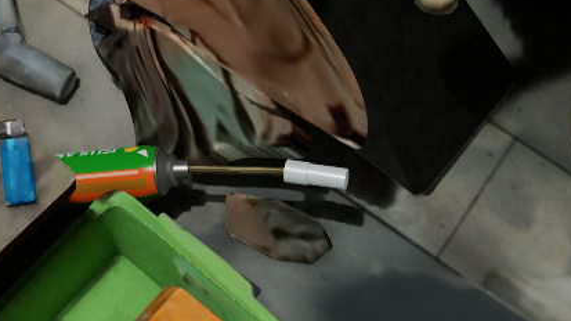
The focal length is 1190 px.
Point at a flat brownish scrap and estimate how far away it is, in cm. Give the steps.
Location: (291, 240)
Endpoints: (225, 206), (326, 253)
Size in the image = sqrt((326 - 225)^2 + (253 - 206)^2) = 111 px
True size: about 11.4 cm
Depth = focal length * true size / size in the image = 1190 * 11.4 / 111 = 122.2 cm
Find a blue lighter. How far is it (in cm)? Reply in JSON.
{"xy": [22, 170], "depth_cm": 99.5}
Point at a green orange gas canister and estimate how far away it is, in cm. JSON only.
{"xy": [137, 169], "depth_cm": 114.4}
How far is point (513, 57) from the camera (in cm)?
137.9
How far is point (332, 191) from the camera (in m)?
1.26
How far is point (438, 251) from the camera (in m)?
1.25
